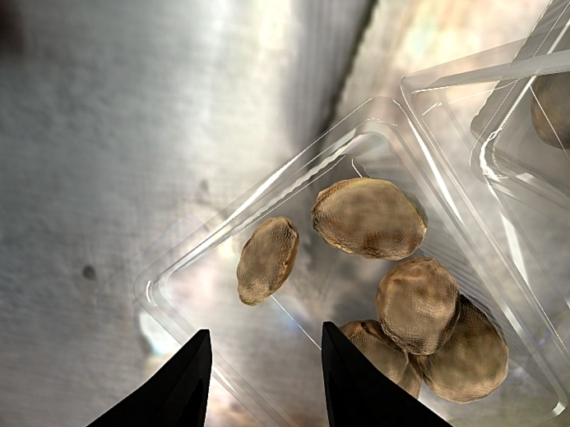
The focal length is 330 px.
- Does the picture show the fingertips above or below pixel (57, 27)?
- Below.
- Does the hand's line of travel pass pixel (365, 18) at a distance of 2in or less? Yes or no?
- No.
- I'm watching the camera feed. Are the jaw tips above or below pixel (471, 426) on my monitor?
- Above.
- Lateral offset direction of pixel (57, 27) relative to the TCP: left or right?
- Left.
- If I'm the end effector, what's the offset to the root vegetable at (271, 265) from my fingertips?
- Right by 0.1in / up by 0.3in / forward by 1.4in.
